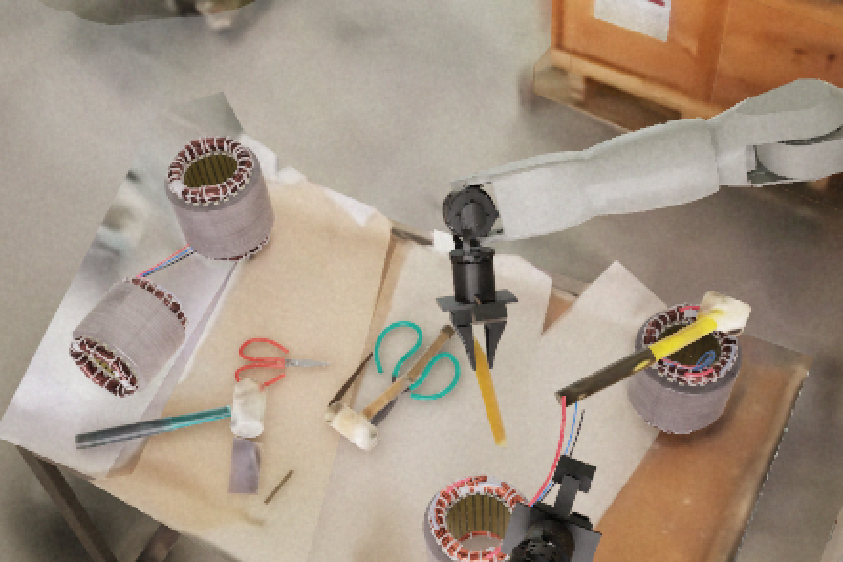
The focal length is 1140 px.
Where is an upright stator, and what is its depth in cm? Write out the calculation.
Pixel: (222, 188)
Edge pixels: (197, 138), (244, 257)
Apparent span = sqrt((244 - 197)^2 + (257 - 138)^2) = 128 px
Physical span ≈ 21.7 cm
Distance = focal length * physical span / apparent span = 1140 * 21.7 / 128 = 193.3 cm
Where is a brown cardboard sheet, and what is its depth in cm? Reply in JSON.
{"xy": [304, 297], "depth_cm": 191.8}
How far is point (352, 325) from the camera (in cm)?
187.0
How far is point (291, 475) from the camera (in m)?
1.719
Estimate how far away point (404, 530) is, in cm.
164.7
